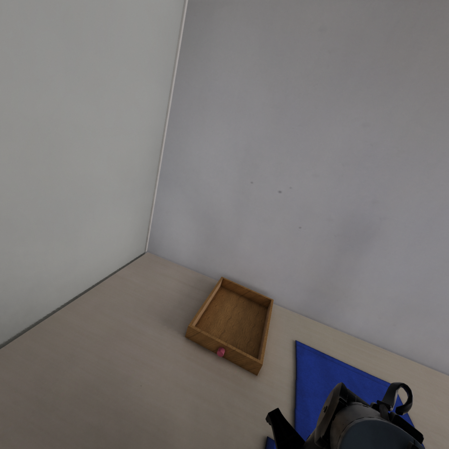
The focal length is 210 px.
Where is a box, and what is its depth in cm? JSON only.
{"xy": [247, 313], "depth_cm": 72.5}
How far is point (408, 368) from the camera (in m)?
0.701
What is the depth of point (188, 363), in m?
0.514
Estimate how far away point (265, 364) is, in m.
0.570
